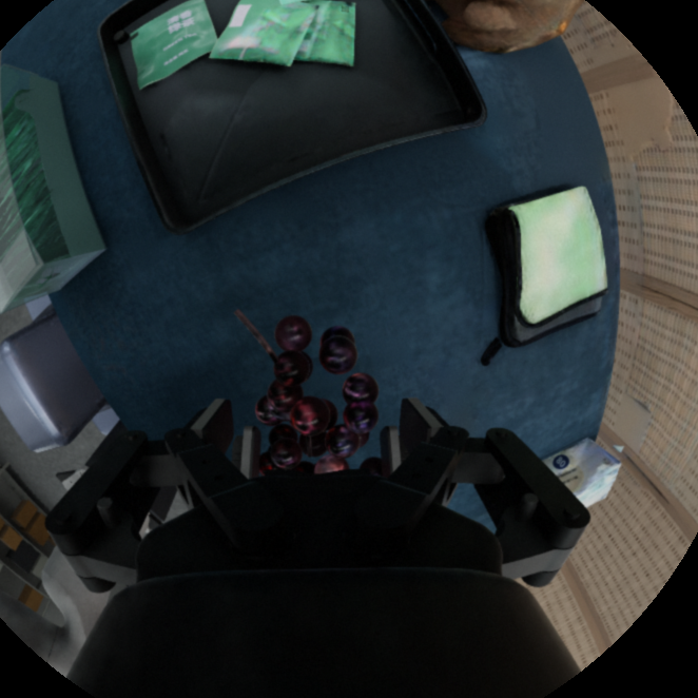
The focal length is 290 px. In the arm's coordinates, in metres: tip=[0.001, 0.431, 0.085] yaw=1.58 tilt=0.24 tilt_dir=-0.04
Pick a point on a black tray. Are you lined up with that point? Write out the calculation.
Black tray: pixel (292, 127)
Going straight down, the gripper lands at: (316, 406)
Gap right in the image ≈ -0.020 m
Gap up in the image ≈ 0.173 m
Image right, in the arm's axes = (cos(yaw), sin(yaw)) = (cos(1.58), sin(1.58)) = (-0.009, 1.000)
Image up, in the arm's axes = (-sin(yaw), cos(yaw)) = (-1.000, -0.009)
Move = gap right * image right + gap up * image up = -0.020 * (-0.009, 1.000) + 0.173 * (-1.000, -0.009) = (-0.173, -0.022) m
Goal = tip + move = (0.001, 0.431) + (-0.173, -0.022) = (-0.172, 0.409) m
Distance to move = sqrt((-0.173)^2 + (-0.022)^2) = 0.174 m
Lined up (within 0.02 m)? 0.174 >= 0.02, so no
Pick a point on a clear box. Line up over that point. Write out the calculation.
Clear box: pixel (19, 254)
Going straight down, the gripper lands at: (316, 406)
Gap right in the image ≈ -0.233 m
Gap up in the image ≈ 0.098 m
Image right, in the arm's axes = (cos(yaw), sin(yaw)) = (cos(1.58), sin(1.58)) = (-0.009, 1.000)
Image up, in the arm's axes = (-sin(yaw), cos(yaw)) = (-1.000, -0.009)
Move = gap right * image right + gap up * image up = -0.233 * (-0.009, 1.000) + 0.098 * (-1.000, -0.009) = (-0.096, -0.234) m
Goal = tip + move = (0.001, 0.431) + (-0.096, -0.234) = (-0.095, 0.197) m
Distance to move = sqrt((-0.096)^2 + (-0.234)^2) = 0.253 m
Lined up before the move (within 0.02 m)? 0.253 >= 0.02, so no
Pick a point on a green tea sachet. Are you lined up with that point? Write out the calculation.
Green tea sachet: pixel (250, 39)
Going straight down, the gripper lands at: (316, 406)
Gap right in the image ≈ -0.058 m
Gap up in the image ≈ 0.265 m
Image right, in the arm's axes = (cos(yaw), sin(yaw)) = (cos(1.58), sin(1.58)) = (-0.009, 1.000)
Image up, in the arm's axes = (-sin(yaw), cos(yaw)) = (-1.000, -0.009)
Move = gap right * image right + gap up * image up = -0.058 * (-0.009, 1.000) + 0.265 * (-1.000, -0.009) = (-0.264, -0.060) m
Goal = tip + move = (0.001, 0.431) + (-0.264, -0.060) = (-0.263, 0.371) m
Distance to move = sqrt((-0.264)^2 + (-0.060)^2) = 0.271 m
Lined up (within 0.02 m)? 0.271 >= 0.02, so no
